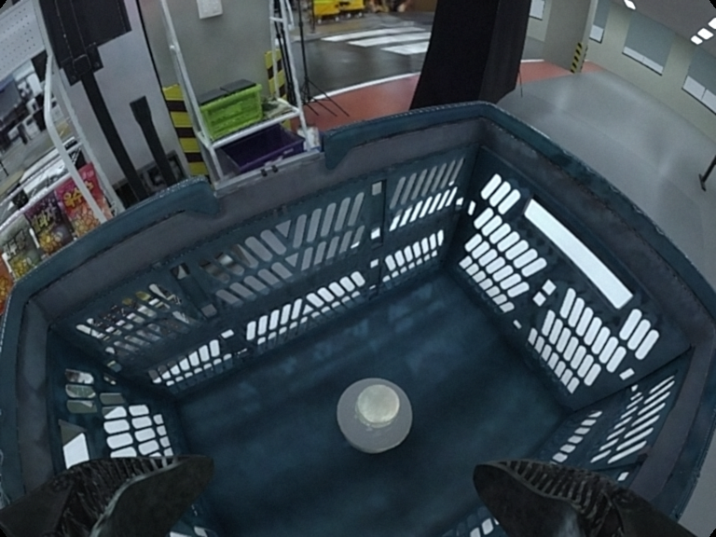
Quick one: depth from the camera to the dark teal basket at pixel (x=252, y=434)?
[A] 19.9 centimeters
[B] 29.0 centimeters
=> [B]
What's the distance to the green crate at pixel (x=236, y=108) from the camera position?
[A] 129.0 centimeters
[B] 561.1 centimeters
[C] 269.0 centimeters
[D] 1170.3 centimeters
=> [A]
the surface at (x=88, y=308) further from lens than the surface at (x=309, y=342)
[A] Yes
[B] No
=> [B]
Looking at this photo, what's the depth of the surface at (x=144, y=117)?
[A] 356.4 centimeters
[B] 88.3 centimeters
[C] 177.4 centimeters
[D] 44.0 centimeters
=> [B]
